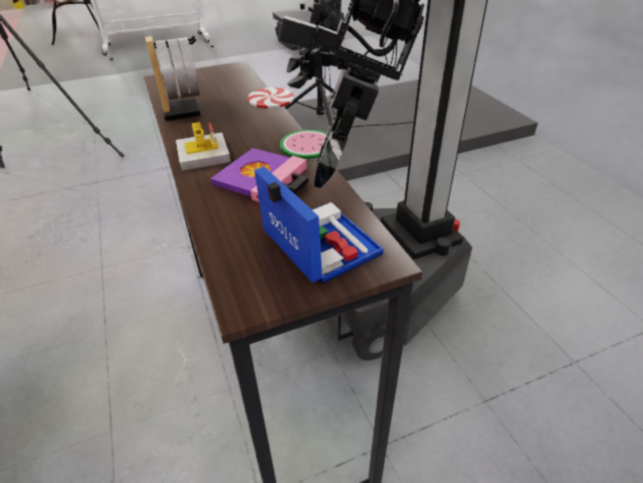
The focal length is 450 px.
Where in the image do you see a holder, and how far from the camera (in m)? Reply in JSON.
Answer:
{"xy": [192, 148], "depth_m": 1.033}

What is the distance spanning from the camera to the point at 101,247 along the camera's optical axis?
2.21 m

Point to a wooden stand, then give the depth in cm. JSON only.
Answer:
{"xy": [193, 110], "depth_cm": 121.9}

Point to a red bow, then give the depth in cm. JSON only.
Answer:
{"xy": [339, 243], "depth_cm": 77.3}

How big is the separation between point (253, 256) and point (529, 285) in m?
1.56

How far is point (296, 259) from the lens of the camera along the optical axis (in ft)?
2.42

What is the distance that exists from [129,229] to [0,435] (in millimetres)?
1075

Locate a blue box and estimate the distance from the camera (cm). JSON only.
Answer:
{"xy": [287, 231], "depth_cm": 72.4}

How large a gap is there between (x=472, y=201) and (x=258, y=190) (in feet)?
6.28

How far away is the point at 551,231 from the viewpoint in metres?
2.23

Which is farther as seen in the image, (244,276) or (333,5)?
(333,5)

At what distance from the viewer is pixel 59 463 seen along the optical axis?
4.653 feet

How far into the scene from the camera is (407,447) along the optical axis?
1.44 m

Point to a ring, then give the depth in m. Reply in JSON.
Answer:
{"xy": [161, 47], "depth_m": 1.106}

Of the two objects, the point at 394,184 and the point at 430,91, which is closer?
the point at 430,91

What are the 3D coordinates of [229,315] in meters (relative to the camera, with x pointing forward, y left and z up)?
(0.689, 0.140, -0.112)

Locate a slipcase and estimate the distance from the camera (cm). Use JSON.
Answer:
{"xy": [231, 177], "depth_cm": 95.7}

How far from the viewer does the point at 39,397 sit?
159.3 cm

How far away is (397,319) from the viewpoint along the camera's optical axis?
824mm

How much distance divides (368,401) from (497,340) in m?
0.57

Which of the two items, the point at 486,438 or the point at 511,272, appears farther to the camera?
the point at 511,272

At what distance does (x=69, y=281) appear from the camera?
6.670 ft

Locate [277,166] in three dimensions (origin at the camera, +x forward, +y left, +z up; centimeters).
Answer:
(98.4, 9.5, 16.2)
